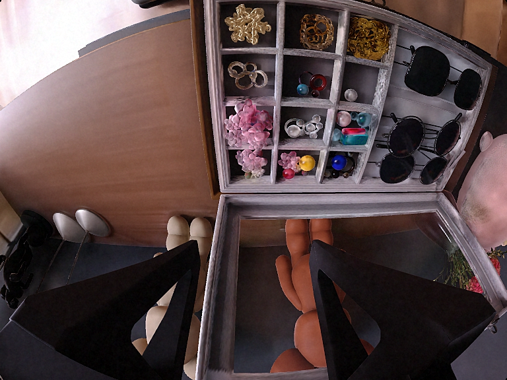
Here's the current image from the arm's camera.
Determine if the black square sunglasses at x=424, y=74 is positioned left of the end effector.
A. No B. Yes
A.
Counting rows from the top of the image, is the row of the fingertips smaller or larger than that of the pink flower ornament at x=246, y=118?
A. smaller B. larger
B.
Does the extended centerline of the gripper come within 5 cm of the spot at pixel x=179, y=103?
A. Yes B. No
B.
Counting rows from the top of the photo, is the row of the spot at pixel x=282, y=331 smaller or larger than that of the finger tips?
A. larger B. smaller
A.
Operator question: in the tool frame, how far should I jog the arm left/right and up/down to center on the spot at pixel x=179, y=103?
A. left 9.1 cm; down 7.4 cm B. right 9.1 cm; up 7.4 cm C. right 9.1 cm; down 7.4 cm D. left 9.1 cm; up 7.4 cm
D.
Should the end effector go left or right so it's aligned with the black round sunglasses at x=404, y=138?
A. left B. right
B.
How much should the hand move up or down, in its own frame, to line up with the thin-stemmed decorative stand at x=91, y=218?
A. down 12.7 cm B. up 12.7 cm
A.
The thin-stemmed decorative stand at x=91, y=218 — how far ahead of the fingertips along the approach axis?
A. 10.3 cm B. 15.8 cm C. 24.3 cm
C.
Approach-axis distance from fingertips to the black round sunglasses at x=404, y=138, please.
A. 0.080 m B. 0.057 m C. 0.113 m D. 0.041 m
C.
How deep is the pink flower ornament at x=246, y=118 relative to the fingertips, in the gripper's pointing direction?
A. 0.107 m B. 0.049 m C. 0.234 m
A.
